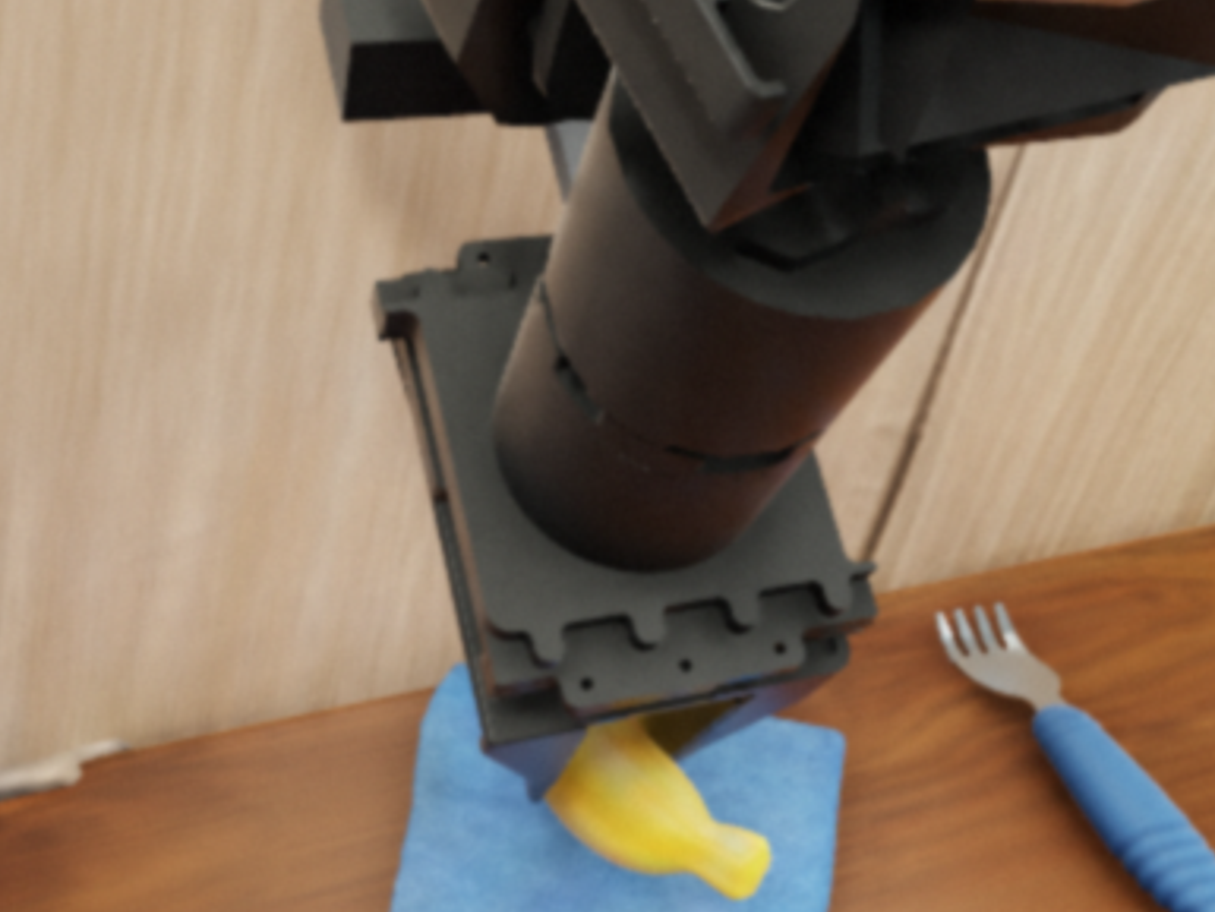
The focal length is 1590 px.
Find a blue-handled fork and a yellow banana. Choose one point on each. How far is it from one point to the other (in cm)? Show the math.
Blue-handled fork: at (1166, 847), depth: about 40.1 cm
Yellow banana: at (632, 777), depth: about 36.2 cm
Gap across the image: about 13.5 cm
Depth gap = 40.1 - 36.2 = 3.9 cm
Total distance = sqrt(gap across the image^2 + depth gap^2) = sqrt(13.5^2 + 3.9^2) = 14.1 cm
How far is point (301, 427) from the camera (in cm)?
40.7
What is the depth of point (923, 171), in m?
0.223
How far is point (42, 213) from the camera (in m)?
0.354
